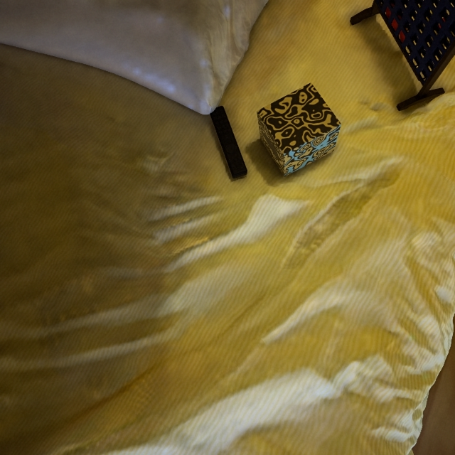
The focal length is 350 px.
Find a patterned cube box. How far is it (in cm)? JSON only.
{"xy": [304, 136], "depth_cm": 68.1}
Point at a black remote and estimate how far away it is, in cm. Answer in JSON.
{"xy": [229, 137], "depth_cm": 78.3}
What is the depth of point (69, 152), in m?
0.783
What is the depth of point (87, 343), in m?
0.657
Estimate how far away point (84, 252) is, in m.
0.704
